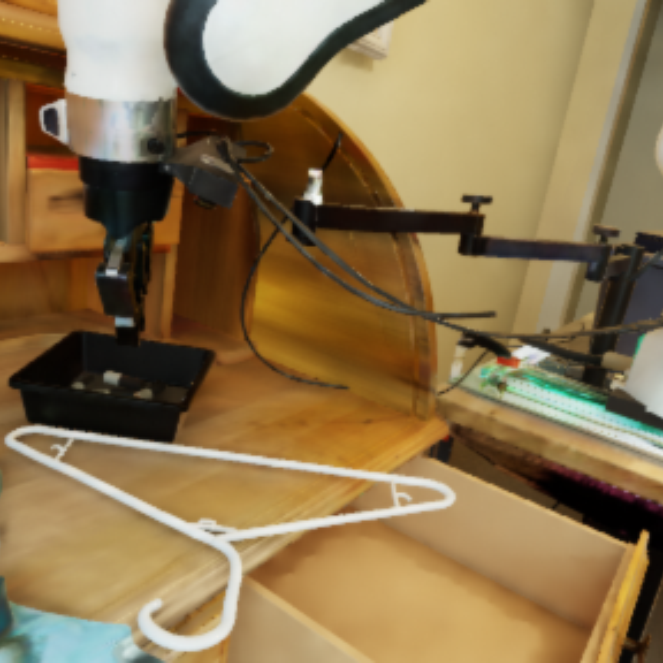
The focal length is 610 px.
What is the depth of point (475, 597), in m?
0.691
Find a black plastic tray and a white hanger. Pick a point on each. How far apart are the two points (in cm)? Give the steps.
Black plastic tray: pixel (118, 415), depth ≈ 59.1 cm
White hanger: pixel (226, 618), depth ≈ 39.0 cm
Difference across the image ≈ 16.5 cm
Depth difference = 59.1 − 39.0 = 20.1 cm
Straight-line distance = √(difference across the image² + depth difference²) = √(16.5² + 20.1²) = 26.0 cm
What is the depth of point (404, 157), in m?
1.713
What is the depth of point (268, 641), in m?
0.502
